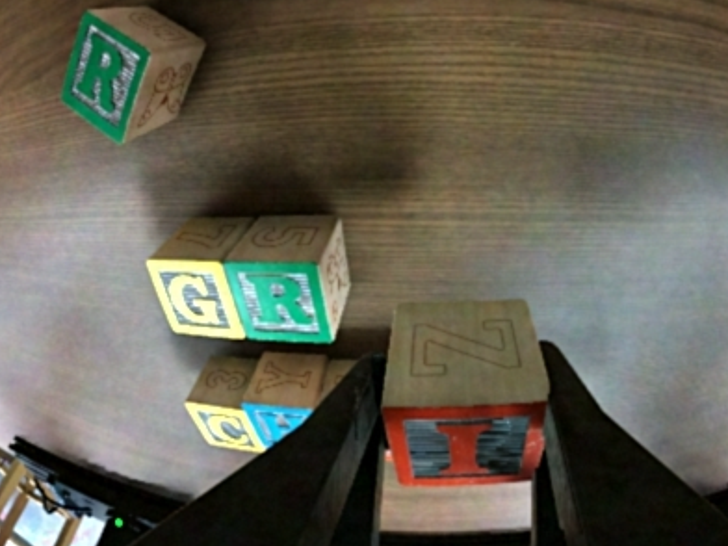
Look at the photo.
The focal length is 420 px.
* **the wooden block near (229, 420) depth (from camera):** 6.5 in
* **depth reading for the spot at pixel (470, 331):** 3.3 in
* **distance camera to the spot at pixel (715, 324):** 5.5 in
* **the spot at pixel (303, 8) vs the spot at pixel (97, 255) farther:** the spot at pixel (97, 255)
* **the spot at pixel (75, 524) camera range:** 41.1 in
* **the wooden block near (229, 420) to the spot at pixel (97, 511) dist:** 12.6 in
